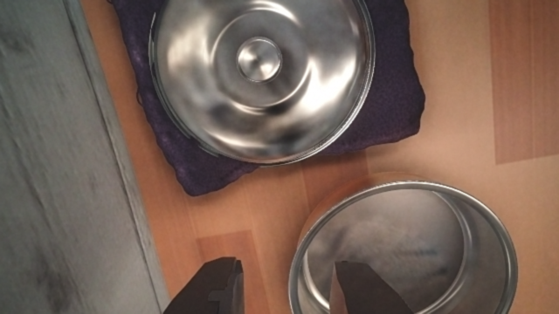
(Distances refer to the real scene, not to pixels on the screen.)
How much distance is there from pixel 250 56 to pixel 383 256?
119mm

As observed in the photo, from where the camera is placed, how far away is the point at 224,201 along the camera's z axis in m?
0.19

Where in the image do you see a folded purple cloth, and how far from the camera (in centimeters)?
[383, 104], 16.3 centimeters

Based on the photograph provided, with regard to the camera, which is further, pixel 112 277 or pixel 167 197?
pixel 167 197

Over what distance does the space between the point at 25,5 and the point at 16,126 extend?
44 millimetres

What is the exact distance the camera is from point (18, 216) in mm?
105

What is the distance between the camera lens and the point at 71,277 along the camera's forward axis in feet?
0.40

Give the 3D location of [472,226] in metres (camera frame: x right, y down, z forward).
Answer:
(0.092, 0.033, 0.185)

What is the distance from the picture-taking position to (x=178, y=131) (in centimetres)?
16.6

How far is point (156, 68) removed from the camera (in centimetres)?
15.5

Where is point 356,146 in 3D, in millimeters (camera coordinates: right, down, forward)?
(33, -5, 167)

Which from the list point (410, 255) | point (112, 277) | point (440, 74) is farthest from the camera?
point (410, 255)

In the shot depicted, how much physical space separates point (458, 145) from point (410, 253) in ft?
0.19

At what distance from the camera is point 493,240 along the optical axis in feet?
0.55

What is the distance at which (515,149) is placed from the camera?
178mm

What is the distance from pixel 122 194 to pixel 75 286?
0.05m

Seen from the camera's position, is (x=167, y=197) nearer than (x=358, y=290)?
No

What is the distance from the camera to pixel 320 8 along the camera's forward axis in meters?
0.14
